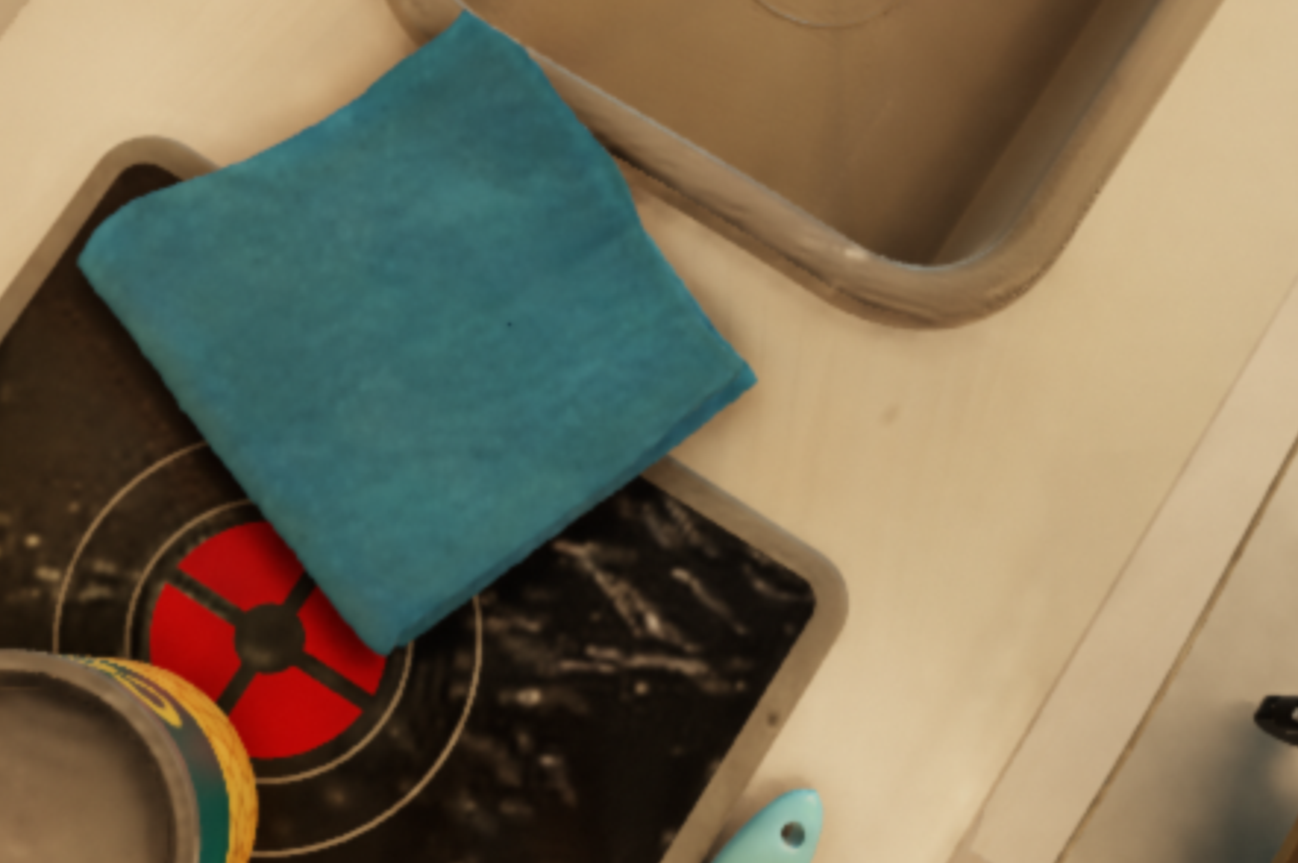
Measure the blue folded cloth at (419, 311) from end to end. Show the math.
True size ≈ 10.7 cm
Opposite edges: (220, 458), (616, 166)
Size in pixels = sqrt((616 - 220)^2 + (458 - 166)^2) = 492 px
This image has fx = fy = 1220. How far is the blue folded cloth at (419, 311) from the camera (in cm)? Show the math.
Distance from the camera = focal length * true size / size in pixels = 1220 * 10.7 / 492 = 26.5 cm
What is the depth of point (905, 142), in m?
0.349
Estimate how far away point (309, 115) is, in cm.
27.8
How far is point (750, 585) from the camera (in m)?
0.266
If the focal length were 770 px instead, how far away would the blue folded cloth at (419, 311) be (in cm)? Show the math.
Distance from the camera = focal length * true size / size in pixels = 770 * 10.7 / 492 = 16.7 cm
